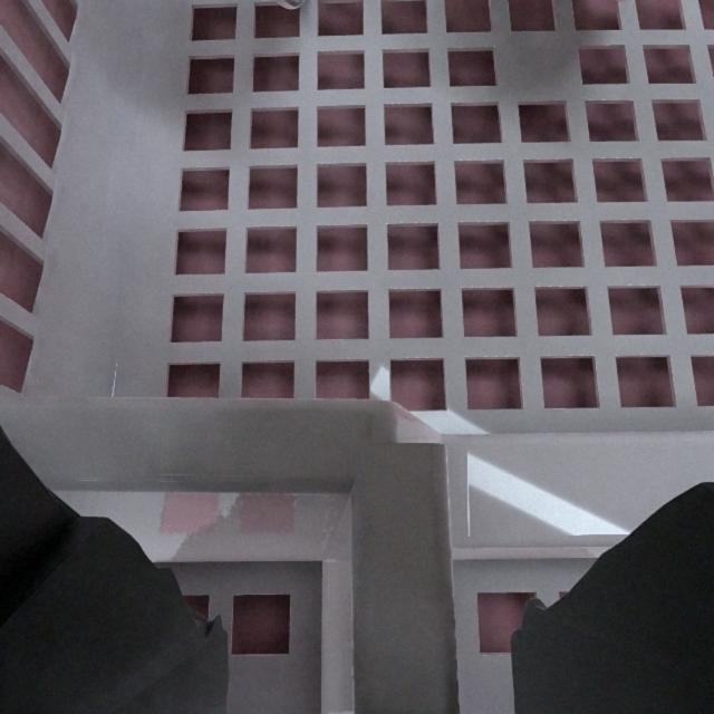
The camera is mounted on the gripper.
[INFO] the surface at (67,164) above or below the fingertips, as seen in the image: above
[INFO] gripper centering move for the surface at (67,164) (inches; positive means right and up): [-3, 3]
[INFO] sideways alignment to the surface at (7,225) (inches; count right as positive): -3
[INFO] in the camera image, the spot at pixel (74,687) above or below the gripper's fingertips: below
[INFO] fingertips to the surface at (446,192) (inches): 5
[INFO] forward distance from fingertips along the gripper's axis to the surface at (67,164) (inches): 4
